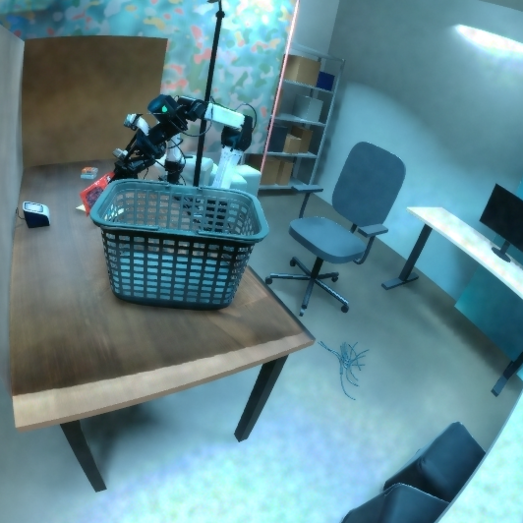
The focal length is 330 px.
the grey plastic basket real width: 368 mm
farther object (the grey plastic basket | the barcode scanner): The barcode scanner
